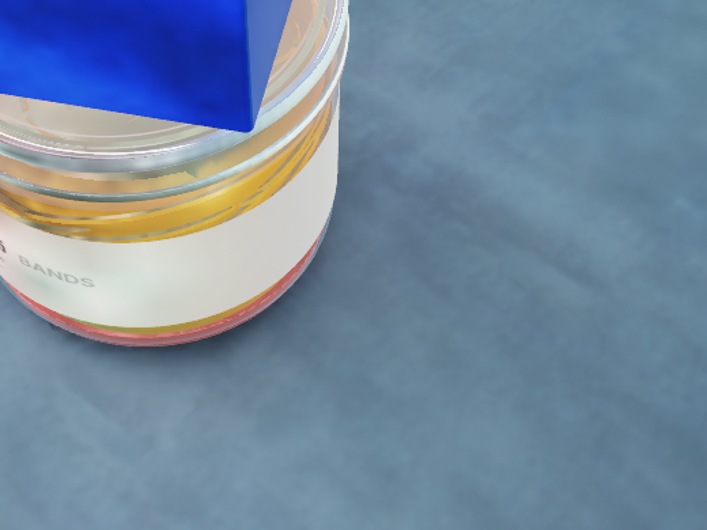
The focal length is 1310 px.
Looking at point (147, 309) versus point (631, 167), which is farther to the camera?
point (631, 167)

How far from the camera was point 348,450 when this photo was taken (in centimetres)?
26.1

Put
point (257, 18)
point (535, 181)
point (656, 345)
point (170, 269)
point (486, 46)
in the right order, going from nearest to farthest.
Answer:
1. point (257, 18)
2. point (170, 269)
3. point (656, 345)
4. point (535, 181)
5. point (486, 46)

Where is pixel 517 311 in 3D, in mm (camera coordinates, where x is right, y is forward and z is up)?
(35, 280, -10)

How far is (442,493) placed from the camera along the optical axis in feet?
0.840

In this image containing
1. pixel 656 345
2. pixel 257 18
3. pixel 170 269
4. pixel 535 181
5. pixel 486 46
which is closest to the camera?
pixel 257 18

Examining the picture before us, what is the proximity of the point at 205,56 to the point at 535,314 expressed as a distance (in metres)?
0.107

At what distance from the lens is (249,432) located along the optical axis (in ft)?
0.861

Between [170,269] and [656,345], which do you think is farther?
[656,345]

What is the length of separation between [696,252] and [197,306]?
0.365 feet

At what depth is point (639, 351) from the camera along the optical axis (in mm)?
275

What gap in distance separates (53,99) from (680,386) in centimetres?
13.8

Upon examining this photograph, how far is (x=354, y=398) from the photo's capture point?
10.52 inches

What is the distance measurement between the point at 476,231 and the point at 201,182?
3.38 inches

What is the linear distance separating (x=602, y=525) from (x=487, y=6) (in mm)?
139

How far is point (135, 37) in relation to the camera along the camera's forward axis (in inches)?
8.01

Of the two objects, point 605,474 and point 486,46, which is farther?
point 486,46

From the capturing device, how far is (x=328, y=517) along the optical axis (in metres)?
0.253

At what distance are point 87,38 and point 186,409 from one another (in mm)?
88

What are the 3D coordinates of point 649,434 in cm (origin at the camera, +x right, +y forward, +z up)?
(5.9, 26.5, -3.4)

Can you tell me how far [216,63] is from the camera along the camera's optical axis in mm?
205

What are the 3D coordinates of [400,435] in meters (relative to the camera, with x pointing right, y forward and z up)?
(0.009, 0.263, -0.034)

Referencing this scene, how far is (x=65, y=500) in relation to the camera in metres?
0.253
